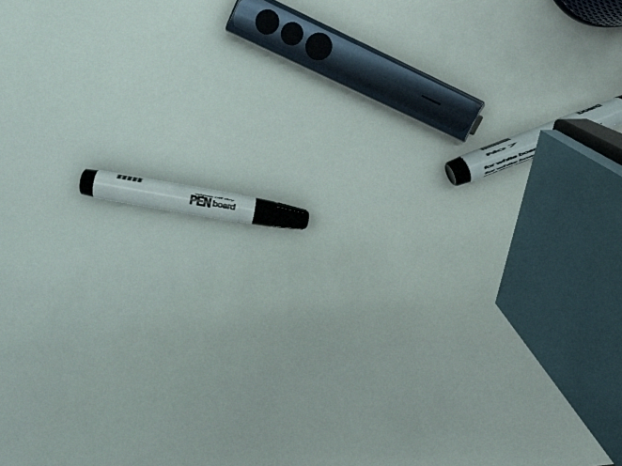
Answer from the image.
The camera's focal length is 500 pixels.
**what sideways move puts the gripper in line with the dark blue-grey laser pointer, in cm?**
Right 5.4cm

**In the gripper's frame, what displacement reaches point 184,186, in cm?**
Left 2.9cm, down 8.5cm and forward 20.1cm

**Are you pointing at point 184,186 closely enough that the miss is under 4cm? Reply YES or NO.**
NO

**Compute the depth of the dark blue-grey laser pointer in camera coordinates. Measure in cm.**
27.3cm

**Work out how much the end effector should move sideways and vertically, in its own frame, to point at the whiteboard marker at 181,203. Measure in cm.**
Left 3.1cm and down 9.3cm

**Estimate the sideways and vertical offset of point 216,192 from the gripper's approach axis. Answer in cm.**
Left 1.1cm and down 8.9cm

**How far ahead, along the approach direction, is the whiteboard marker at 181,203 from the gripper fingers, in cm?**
19.3cm

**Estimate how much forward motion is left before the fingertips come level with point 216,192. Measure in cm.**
20.0cm

